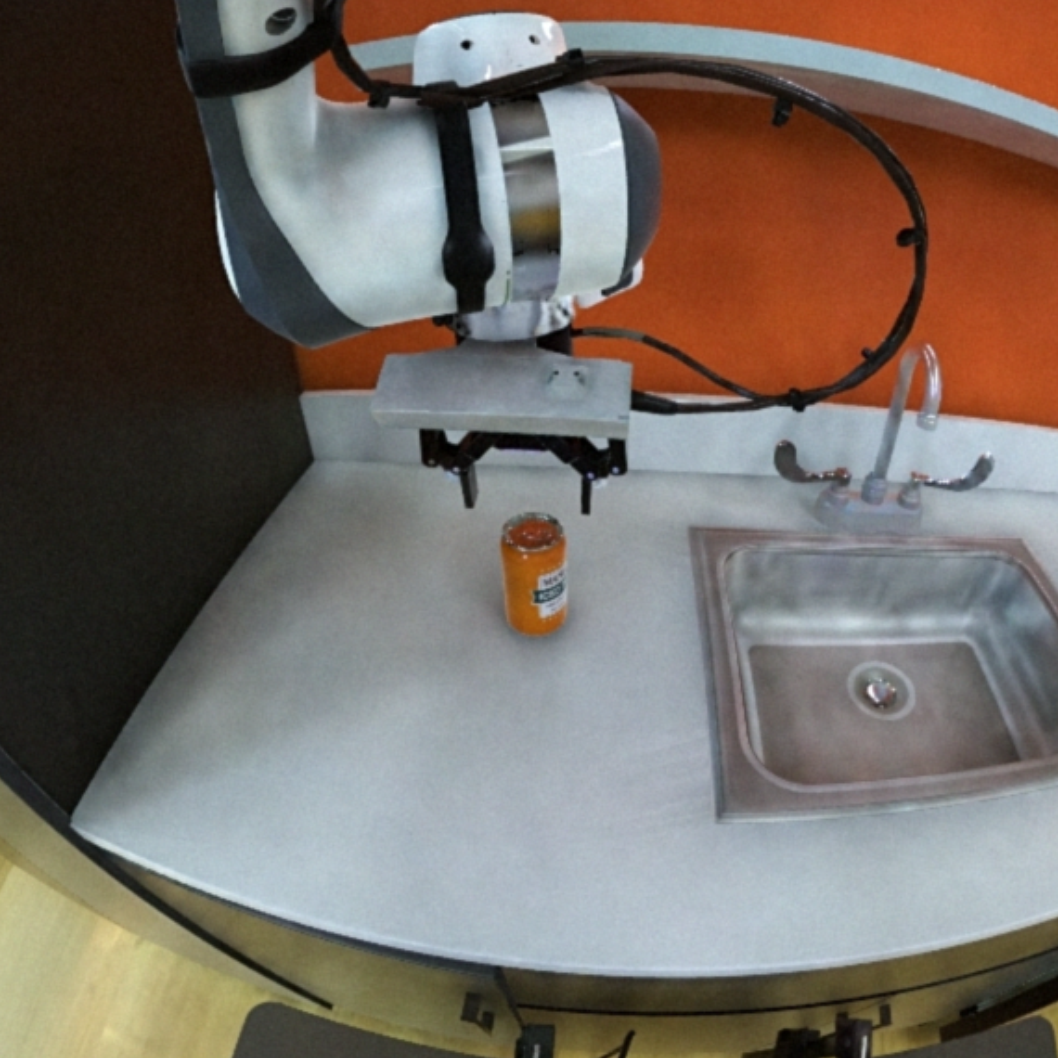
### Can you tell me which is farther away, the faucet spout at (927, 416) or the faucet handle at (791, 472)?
the faucet handle

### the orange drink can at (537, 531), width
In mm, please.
~54 mm

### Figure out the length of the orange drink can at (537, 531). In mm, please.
~113 mm

